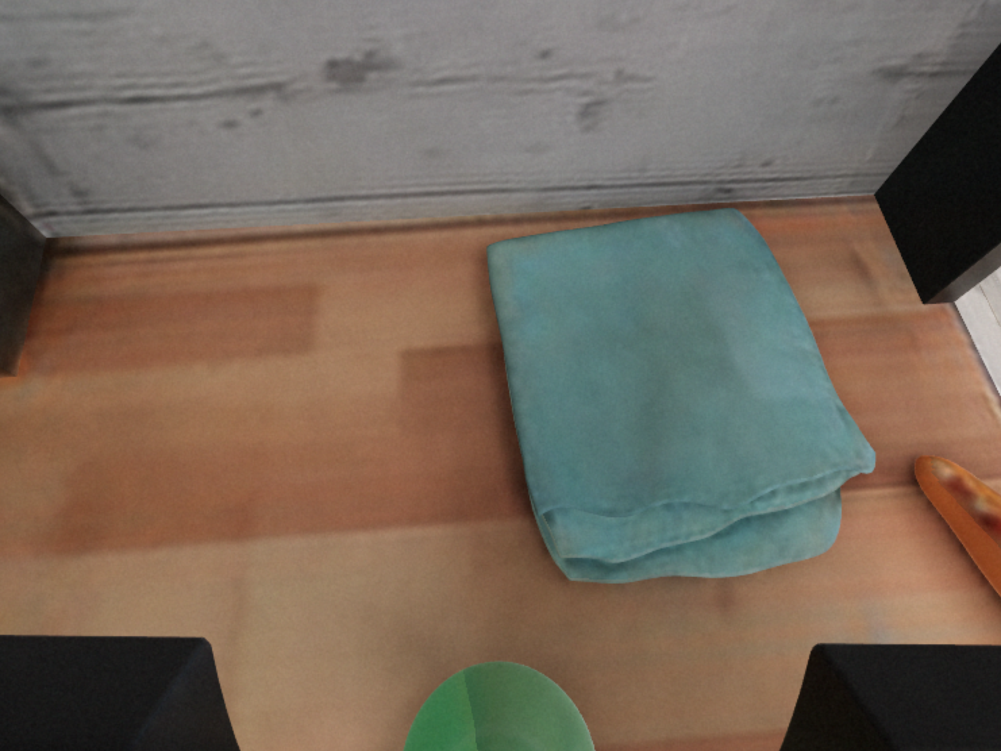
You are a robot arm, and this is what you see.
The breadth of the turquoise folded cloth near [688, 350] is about 10.5 centimetres.
